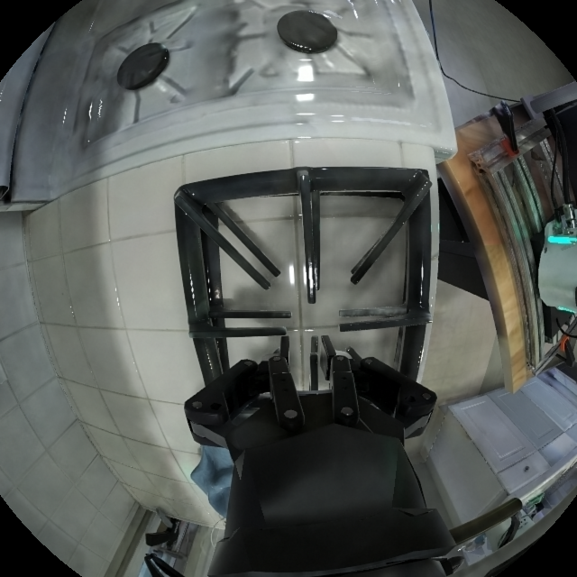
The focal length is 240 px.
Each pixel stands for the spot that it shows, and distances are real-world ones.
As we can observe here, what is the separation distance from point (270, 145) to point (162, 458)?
50.4 centimetres

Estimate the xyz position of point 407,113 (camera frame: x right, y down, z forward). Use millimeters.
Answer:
(129, -190, 195)

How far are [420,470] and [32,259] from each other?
88.44 inches

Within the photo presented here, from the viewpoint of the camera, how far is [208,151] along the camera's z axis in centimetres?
21.3

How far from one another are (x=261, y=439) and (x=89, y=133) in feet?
1.39

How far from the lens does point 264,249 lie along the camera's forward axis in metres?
0.23

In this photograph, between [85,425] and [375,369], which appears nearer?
[375,369]

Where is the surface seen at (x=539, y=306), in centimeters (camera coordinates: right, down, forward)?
(49.1, 3.4, 29.6)

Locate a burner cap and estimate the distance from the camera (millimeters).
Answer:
(131, 73), 195 millimeters

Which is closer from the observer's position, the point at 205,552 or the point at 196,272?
the point at 196,272

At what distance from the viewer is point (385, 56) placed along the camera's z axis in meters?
0.18

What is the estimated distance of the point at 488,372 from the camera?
1262 millimetres

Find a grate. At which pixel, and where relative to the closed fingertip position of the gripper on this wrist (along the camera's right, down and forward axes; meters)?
(402, 178), offset (0.083, -0.141, -0.024)

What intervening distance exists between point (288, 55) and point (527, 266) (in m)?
0.49

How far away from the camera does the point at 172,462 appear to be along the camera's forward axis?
0.33 meters

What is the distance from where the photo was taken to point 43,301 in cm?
26.5

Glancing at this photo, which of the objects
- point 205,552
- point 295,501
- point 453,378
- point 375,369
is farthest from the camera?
point 453,378

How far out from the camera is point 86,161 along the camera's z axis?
228mm

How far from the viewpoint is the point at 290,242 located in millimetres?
231
